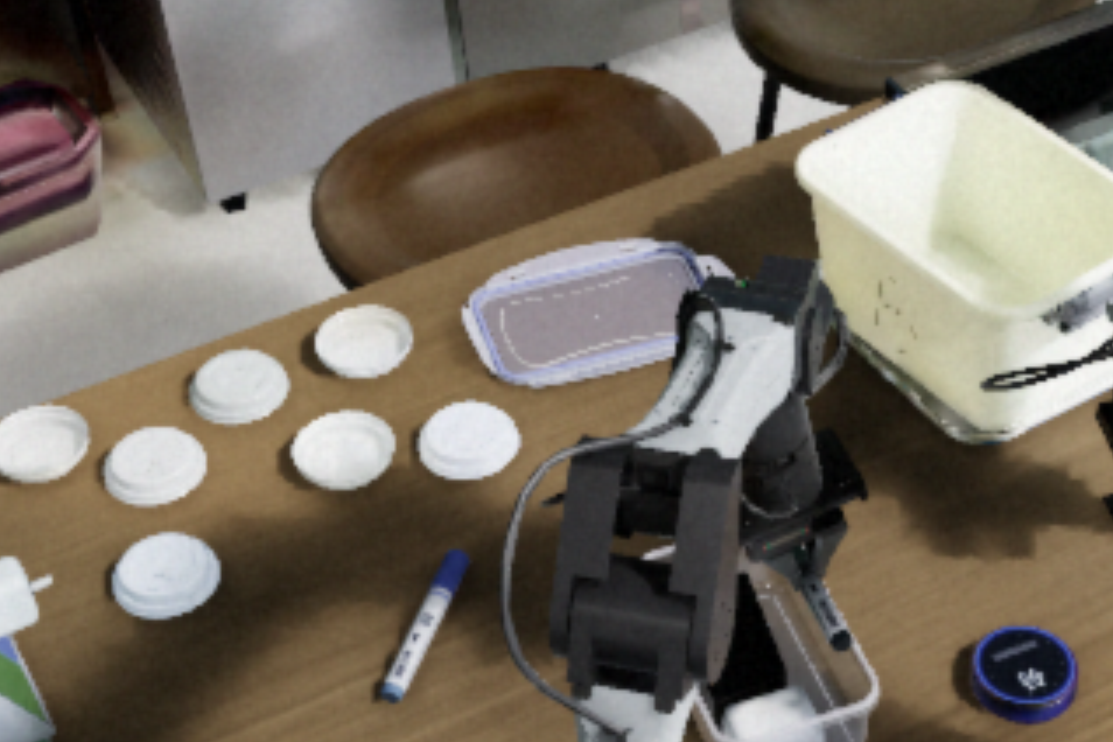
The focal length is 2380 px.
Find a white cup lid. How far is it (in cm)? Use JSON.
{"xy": [148, 463], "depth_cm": 191.8}
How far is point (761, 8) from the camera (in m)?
2.910
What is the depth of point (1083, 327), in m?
1.903
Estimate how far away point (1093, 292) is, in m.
1.842
